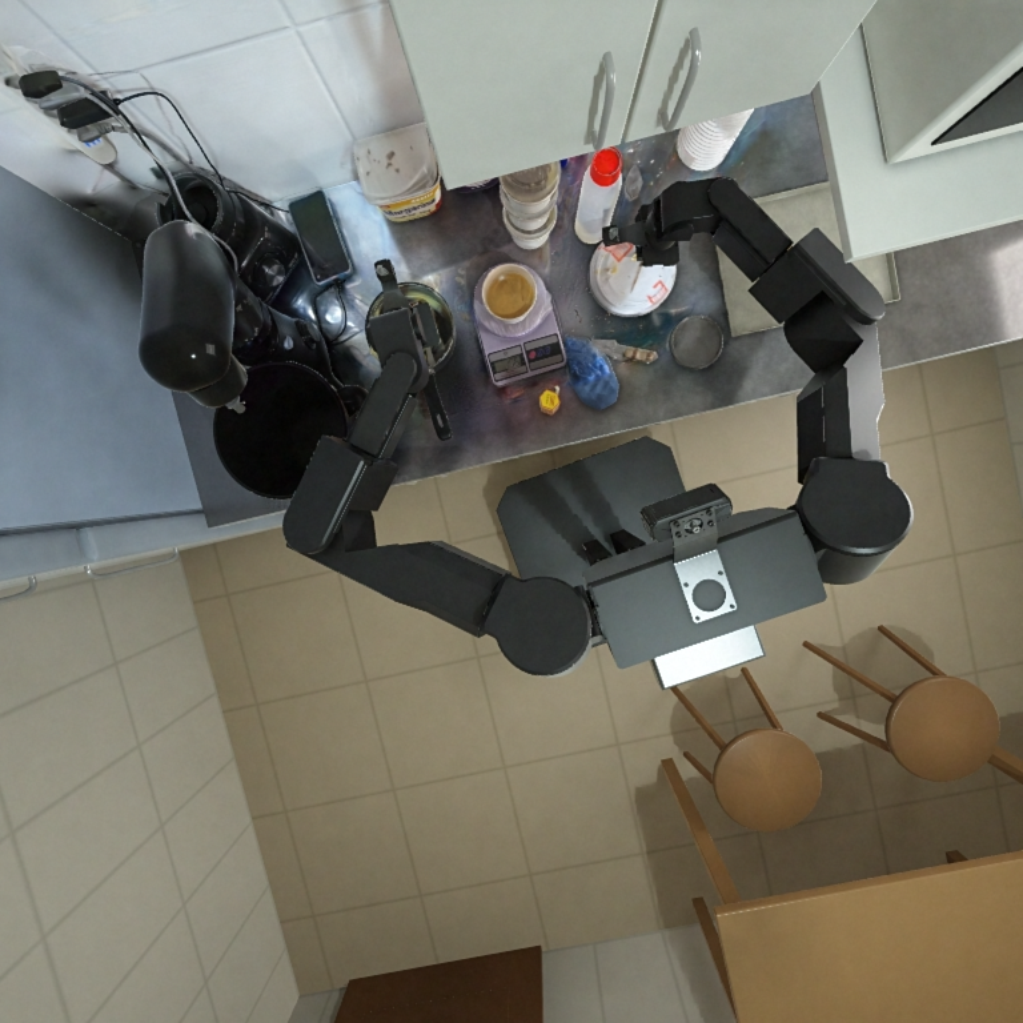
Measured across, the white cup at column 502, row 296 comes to 10.3 centimeters.
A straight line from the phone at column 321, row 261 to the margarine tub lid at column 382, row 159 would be 23.1 centimeters long.
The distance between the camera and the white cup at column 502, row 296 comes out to 101.2 centimeters.
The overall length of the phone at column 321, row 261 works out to 19.3 centimeters.
